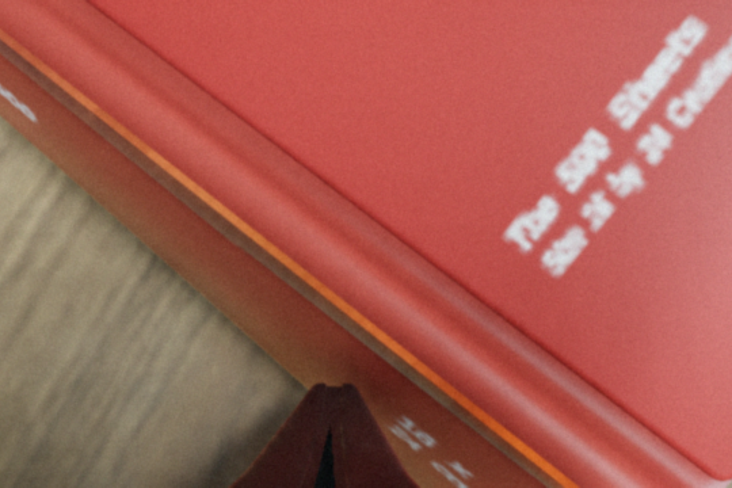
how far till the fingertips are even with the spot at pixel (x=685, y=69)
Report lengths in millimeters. 11
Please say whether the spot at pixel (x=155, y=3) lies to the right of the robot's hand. No.
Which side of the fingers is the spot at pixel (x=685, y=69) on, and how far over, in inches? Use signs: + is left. -1.5
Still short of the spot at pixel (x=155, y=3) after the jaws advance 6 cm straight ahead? No.
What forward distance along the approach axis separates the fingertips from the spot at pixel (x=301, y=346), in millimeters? 8
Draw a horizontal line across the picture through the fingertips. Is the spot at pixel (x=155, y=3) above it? Yes.
